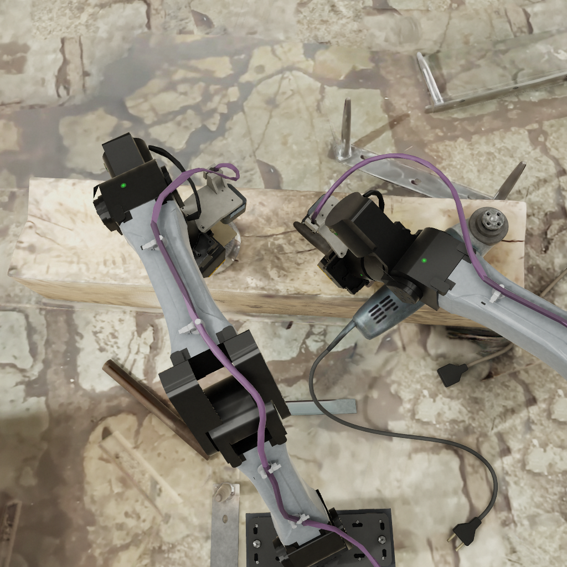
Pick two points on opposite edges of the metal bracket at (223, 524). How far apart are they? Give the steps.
True span ≈ 4.5 cm
Edge pixels: (211, 524), (239, 524)
Apparent span = 239 − 211 = 28 px
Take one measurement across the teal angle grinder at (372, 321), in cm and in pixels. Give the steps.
True span ≈ 4.9 cm
Edge pixels: (361, 306), (381, 333)
Apparent span = √((381 − 361)² + (333 − 306)²) = 34 px
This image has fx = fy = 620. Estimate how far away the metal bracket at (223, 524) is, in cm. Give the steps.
Depth = focal length × true span ÷ apparent span = 620 × 4.5 ÷ 28 = 99.6 cm
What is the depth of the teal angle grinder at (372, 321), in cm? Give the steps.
Depth = focal length × true span ÷ apparent span = 620 × 4.9 ÷ 34 = 89.4 cm
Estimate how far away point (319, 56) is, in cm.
126.8
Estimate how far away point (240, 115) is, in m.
1.241
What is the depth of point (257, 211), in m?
1.016
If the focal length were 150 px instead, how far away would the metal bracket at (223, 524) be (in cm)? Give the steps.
Depth = focal length × true span ÷ apparent span = 150 × 4.5 ÷ 28 = 24.1 cm
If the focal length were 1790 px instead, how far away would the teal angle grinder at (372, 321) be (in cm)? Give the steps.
Depth = focal length × true span ÷ apparent span = 1790 × 4.9 ÷ 34 = 258.0 cm
